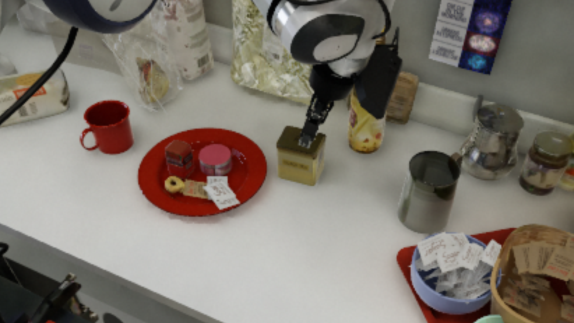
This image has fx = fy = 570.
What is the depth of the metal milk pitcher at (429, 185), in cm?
105.9
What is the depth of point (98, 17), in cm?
43.4
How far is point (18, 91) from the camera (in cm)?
122.5
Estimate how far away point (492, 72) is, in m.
1.153
